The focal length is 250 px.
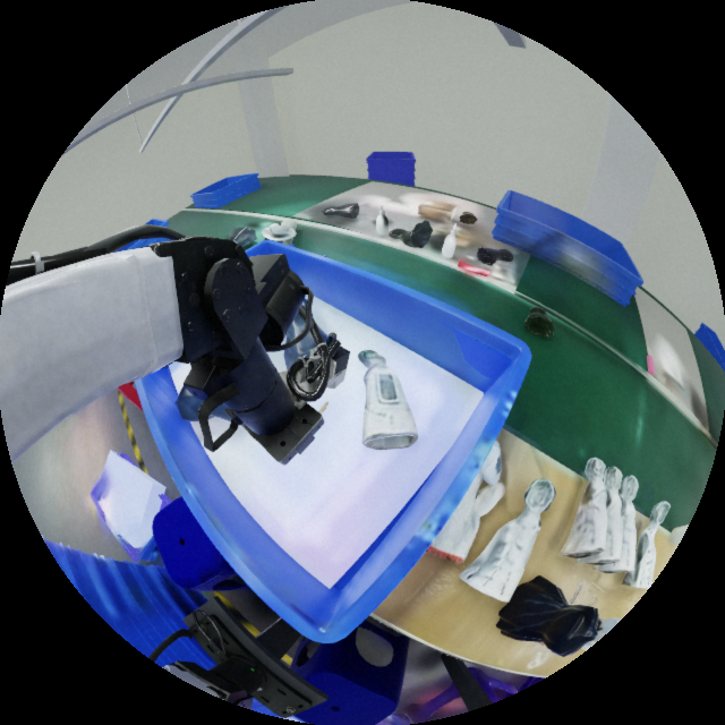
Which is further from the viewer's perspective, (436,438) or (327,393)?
(327,393)

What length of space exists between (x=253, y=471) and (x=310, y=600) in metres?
0.199

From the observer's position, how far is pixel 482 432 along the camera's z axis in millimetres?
228

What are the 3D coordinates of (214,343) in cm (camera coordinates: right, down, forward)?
(-7.8, -1.0, 11.6)

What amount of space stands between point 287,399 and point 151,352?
6.02 inches

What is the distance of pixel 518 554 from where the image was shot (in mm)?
202

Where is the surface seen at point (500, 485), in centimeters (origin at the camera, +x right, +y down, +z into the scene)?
(19.5, 17.4, 29.0)

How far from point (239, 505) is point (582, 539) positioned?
0.472 meters

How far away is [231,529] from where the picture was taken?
195mm

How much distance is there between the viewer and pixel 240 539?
7.49 inches

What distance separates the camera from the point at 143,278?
0.066m

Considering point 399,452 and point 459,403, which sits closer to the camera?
point 399,452

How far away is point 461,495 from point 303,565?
21.6 cm

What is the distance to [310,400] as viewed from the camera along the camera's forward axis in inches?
9.16

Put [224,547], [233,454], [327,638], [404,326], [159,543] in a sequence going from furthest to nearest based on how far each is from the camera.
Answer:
[159,543]
[404,326]
[233,454]
[224,547]
[327,638]

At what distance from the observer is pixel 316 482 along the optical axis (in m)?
0.305

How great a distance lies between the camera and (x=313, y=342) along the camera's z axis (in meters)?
0.394
